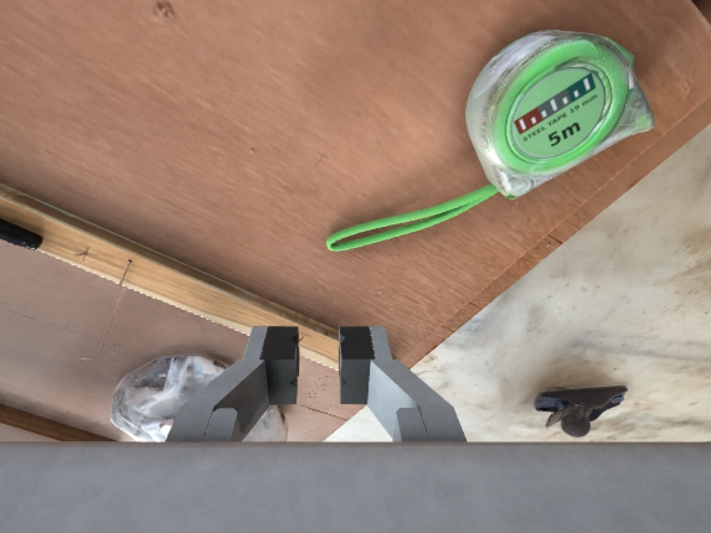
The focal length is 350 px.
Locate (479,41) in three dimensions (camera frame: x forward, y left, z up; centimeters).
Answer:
(16.5, -5.8, 10.8)

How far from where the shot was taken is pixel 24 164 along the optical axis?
0.176m

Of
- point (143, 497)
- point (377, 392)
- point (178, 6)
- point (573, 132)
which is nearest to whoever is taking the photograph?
point (143, 497)

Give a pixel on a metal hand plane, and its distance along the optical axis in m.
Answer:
(580, 404), 0.577 m

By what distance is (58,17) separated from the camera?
0.139 meters

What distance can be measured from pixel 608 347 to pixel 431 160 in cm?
48.8

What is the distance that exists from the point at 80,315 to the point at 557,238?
1.352 feet

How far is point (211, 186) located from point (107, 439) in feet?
1.325

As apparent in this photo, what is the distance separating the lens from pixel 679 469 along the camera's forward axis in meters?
0.070

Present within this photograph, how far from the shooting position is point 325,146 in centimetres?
18.9

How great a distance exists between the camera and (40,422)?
381mm

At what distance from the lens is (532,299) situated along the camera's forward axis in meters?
0.469

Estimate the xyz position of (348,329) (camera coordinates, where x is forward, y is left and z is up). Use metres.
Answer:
(0.113, 0.003, -0.019)

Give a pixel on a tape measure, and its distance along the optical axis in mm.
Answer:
(576, 97), 156 mm

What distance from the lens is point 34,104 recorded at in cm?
15.9

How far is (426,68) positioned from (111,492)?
0.626 feet

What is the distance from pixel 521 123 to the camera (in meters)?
0.161

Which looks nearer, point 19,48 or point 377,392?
point 377,392

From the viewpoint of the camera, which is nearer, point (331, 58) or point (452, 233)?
point (331, 58)
